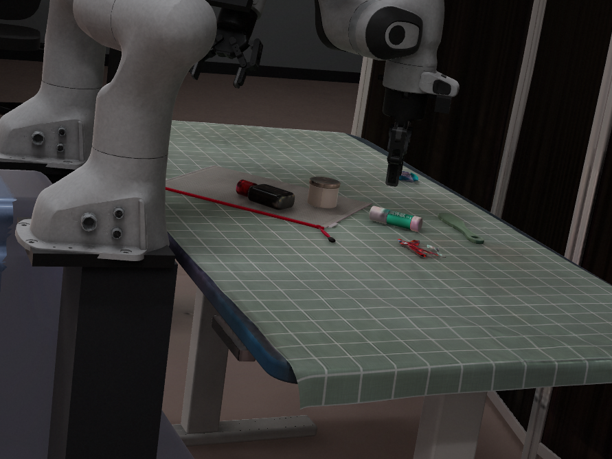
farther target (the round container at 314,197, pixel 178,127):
Pixel 178,127.
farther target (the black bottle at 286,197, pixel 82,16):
The black bottle at 286,197.
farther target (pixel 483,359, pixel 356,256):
Pixel 356,256.
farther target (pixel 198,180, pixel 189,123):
Pixel 189,123.
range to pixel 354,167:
8.1 feet.
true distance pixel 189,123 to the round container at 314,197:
2.2 feet.
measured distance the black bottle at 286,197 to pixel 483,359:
2.1 feet.
